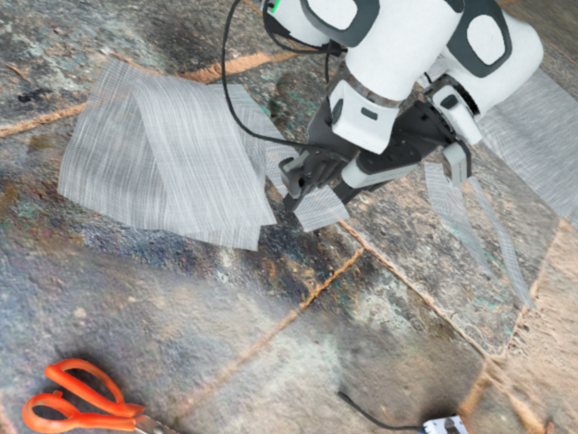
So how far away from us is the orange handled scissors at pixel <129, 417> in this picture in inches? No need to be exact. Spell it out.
twenty-two inches
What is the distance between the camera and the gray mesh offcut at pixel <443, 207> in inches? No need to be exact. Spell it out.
forty-two inches
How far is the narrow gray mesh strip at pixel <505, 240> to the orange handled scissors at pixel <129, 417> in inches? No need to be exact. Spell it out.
thirty inches
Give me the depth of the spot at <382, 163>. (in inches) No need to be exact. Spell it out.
twenty-eight inches
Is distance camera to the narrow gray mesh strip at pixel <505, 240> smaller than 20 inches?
no
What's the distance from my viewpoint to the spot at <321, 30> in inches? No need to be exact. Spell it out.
twenty-seven inches
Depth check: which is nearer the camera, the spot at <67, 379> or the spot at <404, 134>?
the spot at <67, 379>
